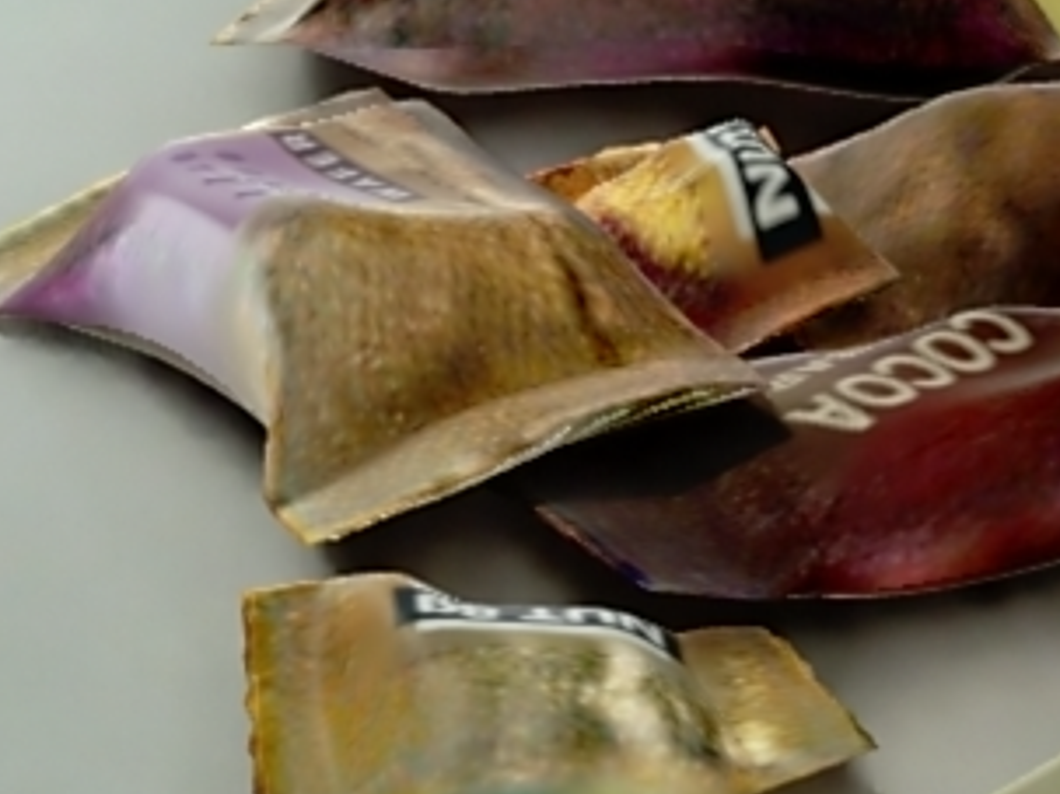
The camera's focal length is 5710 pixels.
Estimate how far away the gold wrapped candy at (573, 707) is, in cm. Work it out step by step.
Real span ~ 4.2 cm
Endpoints: (248, 715), (838, 702)
Span in pixels = sqrt((838 - 248)**2 + (715 - 702)**2) = 590 px
Distance = focal length * real span / span in pixels = 5710 * 4.2 / 590 = 40.6 cm
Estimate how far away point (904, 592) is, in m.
0.425
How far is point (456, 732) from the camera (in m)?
0.396
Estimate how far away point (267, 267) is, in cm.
43.9
